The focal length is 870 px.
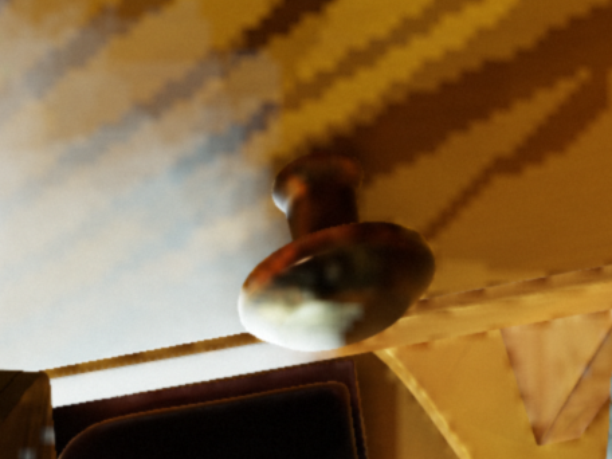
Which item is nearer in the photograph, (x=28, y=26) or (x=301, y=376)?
(x=28, y=26)

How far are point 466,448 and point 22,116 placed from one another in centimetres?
30.3

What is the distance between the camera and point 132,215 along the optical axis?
0.340 feet

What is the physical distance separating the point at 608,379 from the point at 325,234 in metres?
0.243

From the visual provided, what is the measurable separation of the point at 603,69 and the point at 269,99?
3.7 cm

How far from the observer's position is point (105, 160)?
0.094 metres

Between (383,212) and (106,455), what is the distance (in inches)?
10.25

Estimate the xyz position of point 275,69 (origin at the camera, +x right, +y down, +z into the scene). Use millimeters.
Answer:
(-3, -16, 86)

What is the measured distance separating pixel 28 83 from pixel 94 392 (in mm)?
167

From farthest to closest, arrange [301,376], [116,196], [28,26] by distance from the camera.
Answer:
[301,376], [116,196], [28,26]

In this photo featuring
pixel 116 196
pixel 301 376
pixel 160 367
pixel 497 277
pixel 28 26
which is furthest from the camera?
pixel 301 376

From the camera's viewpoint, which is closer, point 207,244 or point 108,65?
point 108,65

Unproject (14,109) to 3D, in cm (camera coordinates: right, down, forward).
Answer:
(-2.8, -1.2, 8.4)

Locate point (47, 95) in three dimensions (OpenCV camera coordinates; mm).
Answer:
(-25, -13, 83)

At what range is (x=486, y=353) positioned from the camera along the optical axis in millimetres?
377

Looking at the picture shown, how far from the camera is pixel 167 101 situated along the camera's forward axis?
0.087 metres

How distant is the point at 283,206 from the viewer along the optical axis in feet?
0.329

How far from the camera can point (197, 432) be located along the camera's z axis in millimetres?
345

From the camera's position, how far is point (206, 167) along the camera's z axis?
0.098 metres

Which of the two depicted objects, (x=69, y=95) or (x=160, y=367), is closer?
(x=69, y=95)

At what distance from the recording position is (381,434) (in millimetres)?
379

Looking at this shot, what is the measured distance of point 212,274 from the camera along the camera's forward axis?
11.9cm

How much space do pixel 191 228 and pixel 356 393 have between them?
0.893 ft
